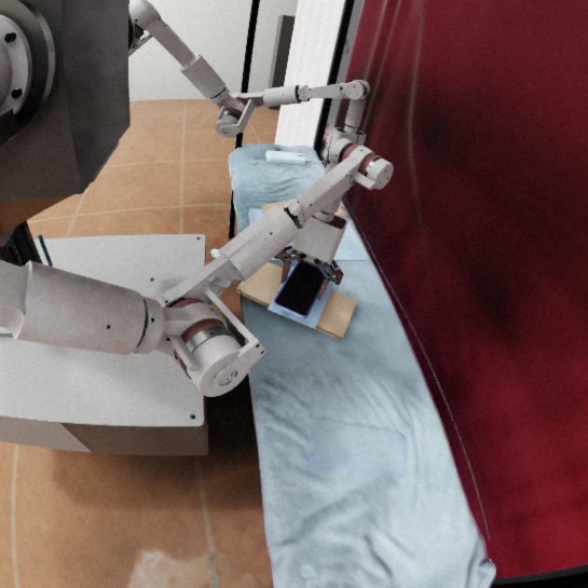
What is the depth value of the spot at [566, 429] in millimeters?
roughly 526 mm
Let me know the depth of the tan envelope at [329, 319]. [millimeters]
roughly 697 mm
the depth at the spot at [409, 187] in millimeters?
roughly 1077 mm
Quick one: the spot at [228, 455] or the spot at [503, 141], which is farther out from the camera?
the spot at [228, 455]
